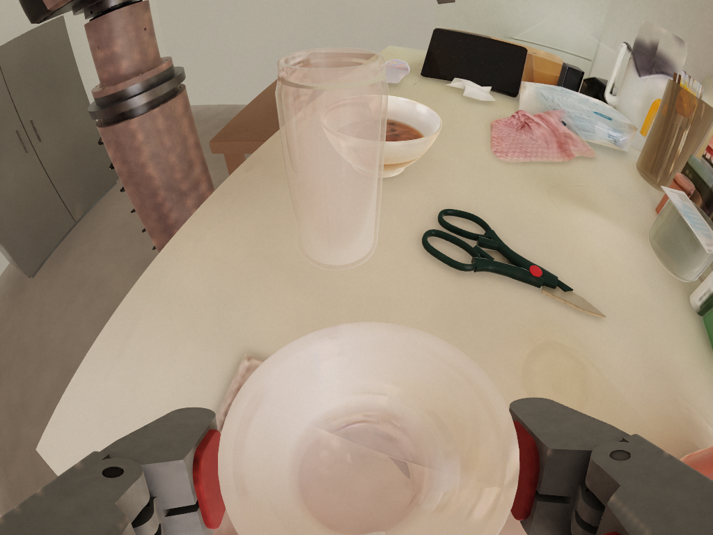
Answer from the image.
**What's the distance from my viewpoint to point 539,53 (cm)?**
Approx. 68.2 centimeters

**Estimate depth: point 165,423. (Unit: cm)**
Approx. 8.8 centimeters

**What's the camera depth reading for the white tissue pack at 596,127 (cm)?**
Approx. 49.1 centimeters

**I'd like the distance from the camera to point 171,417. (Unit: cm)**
Approx. 9.4 centimeters

